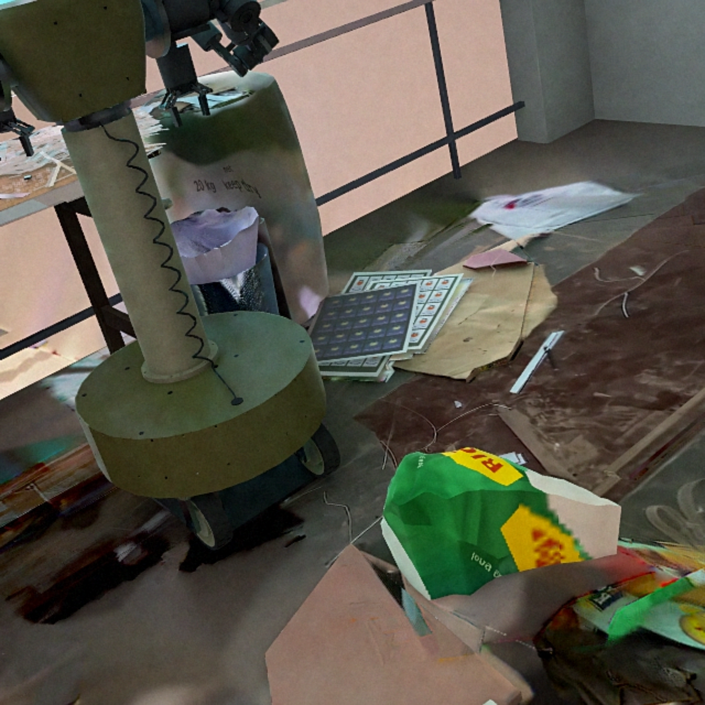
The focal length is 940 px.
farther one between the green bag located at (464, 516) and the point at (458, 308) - the point at (458, 308)
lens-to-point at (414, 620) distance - 182 centimetres
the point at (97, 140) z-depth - 195 centimetres
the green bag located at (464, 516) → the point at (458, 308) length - 124 centimetres
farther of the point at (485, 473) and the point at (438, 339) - the point at (438, 339)
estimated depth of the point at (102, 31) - 187 centimetres
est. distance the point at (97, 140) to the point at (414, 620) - 116 centimetres
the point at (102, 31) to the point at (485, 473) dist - 116 centimetres
